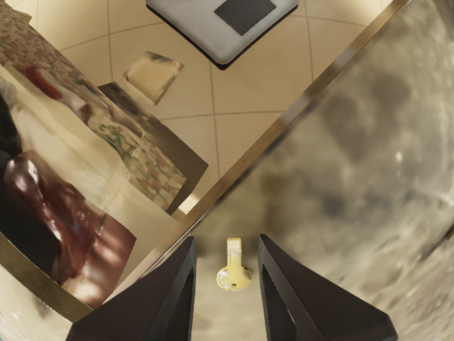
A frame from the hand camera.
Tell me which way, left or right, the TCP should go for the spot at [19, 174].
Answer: left
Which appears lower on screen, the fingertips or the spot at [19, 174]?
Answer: the fingertips
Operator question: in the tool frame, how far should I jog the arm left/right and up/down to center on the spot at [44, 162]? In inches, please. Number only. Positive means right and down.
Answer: (-13.2, 2.2)
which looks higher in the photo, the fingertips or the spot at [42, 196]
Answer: the spot at [42, 196]
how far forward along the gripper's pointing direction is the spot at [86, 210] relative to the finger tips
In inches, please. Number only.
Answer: 9.3
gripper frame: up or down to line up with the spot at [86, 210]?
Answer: down
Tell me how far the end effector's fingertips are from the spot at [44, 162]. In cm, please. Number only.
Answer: 43.2
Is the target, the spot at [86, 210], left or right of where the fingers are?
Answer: left
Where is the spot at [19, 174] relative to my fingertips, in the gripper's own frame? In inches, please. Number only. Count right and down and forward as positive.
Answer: (-14.0, 2.1, 8.2)
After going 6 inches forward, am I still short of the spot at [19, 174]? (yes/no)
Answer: yes
